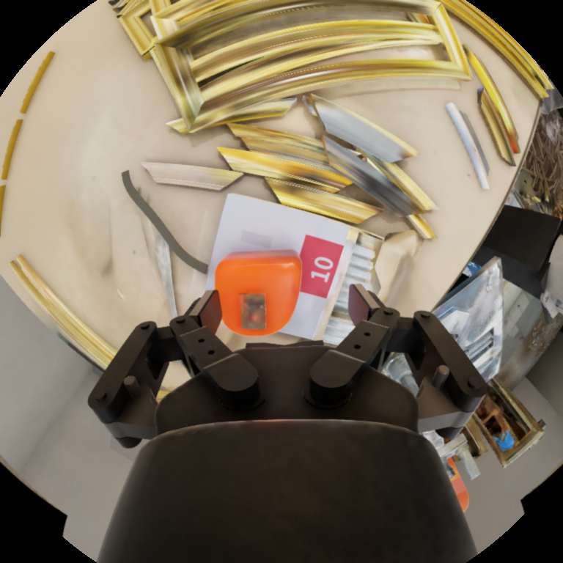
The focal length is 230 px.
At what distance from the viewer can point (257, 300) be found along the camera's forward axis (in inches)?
6.95

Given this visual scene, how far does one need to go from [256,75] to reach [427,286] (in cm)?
30.4

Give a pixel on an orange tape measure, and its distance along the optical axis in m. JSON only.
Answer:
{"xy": [247, 283], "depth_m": 0.175}

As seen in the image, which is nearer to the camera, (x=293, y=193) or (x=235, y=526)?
(x=235, y=526)

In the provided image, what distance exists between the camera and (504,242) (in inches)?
13.69

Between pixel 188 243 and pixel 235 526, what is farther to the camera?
pixel 188 243

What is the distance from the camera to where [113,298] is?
0.840 ft

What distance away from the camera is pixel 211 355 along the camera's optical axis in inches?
2.87

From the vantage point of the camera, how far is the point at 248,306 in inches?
7.03

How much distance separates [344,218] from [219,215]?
124 millimetres

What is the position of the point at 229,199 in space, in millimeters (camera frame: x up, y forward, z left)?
(70, 186, 44)

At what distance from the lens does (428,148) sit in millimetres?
190

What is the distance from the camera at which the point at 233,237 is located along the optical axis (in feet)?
0.653

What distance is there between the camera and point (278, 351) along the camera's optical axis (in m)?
0.084

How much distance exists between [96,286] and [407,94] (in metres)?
0.452

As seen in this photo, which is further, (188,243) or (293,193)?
(188,243)

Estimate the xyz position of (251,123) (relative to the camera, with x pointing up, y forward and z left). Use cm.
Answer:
(15.3, 18.7, 2.9)

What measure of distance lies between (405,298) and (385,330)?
0.210 meters
